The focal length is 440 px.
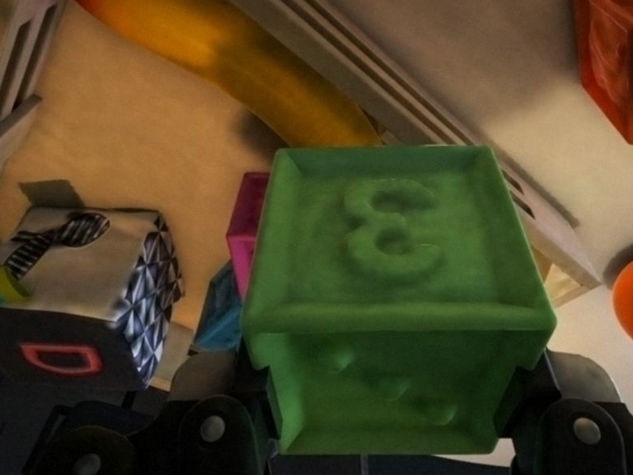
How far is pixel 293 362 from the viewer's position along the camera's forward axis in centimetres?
8.7

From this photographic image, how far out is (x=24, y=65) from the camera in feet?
0.650

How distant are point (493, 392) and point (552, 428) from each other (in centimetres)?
2.0

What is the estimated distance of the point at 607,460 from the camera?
64 millimetres

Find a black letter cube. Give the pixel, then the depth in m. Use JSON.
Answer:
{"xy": [129, 286], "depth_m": 0.243}

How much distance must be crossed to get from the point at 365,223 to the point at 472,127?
0.172 meters

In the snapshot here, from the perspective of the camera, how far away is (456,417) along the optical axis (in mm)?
100

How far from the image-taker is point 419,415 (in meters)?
0.100

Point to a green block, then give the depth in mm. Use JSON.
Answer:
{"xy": [344, 251], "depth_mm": 86}

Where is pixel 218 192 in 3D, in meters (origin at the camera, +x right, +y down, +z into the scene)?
(-0.059, -0.027, 0.270)

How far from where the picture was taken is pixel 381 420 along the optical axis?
10.3 cm

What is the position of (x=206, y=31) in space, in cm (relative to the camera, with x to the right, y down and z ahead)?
(-4.2, -7.9, 17.1)

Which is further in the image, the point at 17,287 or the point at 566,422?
the point at 17,287

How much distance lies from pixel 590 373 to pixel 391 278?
0.141 feet

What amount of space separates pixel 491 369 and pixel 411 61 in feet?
0.559

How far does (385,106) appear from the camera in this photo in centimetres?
17.1

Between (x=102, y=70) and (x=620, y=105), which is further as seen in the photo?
(x=102, y=70)

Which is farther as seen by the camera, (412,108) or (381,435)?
(412,108)

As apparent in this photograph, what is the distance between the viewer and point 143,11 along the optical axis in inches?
6.66
